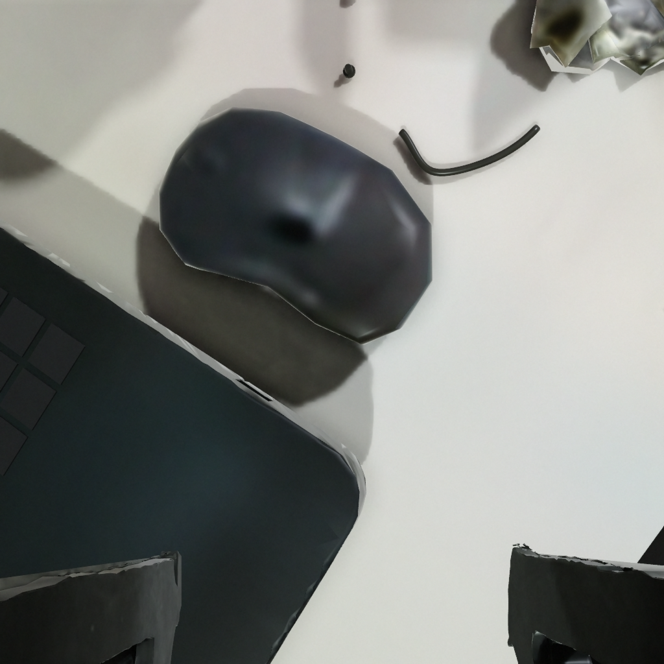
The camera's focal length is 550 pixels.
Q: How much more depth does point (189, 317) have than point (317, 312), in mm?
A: about 37 mm
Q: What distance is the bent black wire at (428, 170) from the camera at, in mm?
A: about 206 mm
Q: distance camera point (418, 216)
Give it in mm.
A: about 185 mm
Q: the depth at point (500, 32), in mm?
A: about 207 mm
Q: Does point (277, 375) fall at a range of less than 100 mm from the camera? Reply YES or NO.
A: NO
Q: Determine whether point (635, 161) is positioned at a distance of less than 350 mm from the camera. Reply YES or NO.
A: YES
